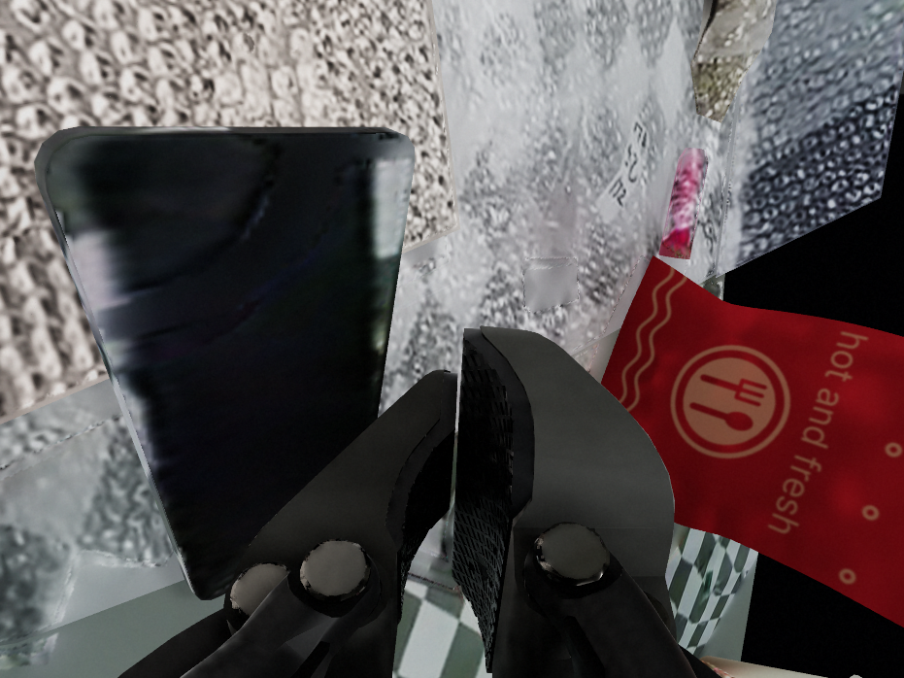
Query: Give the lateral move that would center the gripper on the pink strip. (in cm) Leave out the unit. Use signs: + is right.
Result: +10.9
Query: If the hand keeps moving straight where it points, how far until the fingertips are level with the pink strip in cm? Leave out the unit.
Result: 21.2
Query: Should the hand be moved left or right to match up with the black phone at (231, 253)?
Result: left
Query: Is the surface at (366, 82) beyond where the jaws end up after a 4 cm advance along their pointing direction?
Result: Yes
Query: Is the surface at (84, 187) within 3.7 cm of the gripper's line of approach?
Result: No
